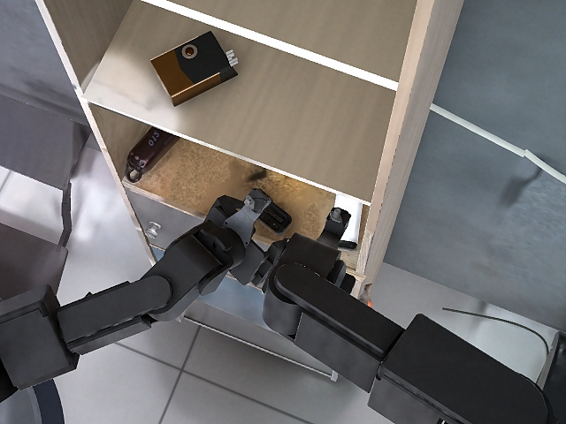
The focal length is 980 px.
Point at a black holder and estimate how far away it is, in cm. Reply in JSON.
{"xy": [287, 225], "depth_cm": 142.8}
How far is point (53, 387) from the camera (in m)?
2.260
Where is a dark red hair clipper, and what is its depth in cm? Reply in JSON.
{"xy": [146, 154], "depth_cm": 144.9}
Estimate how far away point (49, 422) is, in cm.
222.5
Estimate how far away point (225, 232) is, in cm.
131.0
